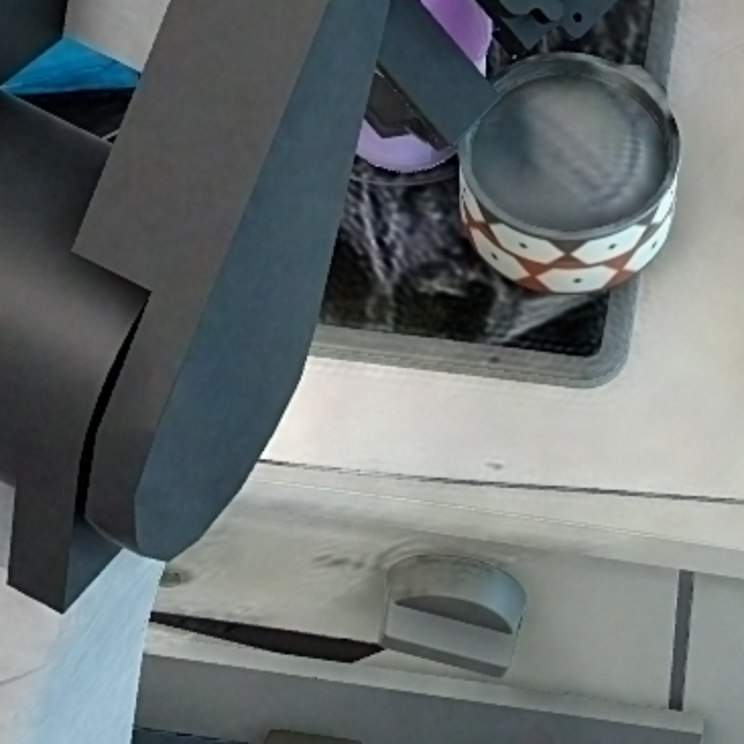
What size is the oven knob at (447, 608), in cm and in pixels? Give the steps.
True size ≈ 4.1 cm
Edges: (384, 592), (519, 627)
Apparent size = √((519 - 384)² + (627 - 592)²) = 139 px
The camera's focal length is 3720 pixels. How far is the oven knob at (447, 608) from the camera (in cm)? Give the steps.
Depth = focal length × true size / apparent size = 3720 × 4.1 / 139 = 109.7 cm
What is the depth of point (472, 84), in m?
0.96
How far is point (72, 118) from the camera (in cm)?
110.7
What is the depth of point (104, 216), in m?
0.62
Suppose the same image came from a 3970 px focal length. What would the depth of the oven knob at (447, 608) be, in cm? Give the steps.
Depth = focal length × true size / apparent size = 3970 × 4.1 / 139 = 117.1 cm
